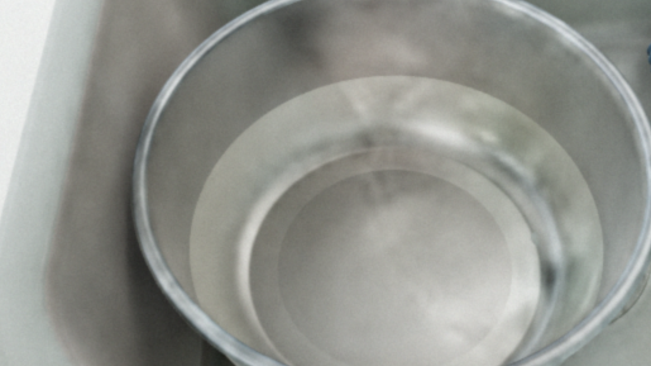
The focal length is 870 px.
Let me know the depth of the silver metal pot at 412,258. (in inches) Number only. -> 9.2
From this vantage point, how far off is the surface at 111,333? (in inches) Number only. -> 7.0
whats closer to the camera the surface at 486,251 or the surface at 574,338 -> surface at 574,338
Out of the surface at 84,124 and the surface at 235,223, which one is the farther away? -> surface at 235,223
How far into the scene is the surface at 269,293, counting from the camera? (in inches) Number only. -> 9.1
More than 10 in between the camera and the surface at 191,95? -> Nope
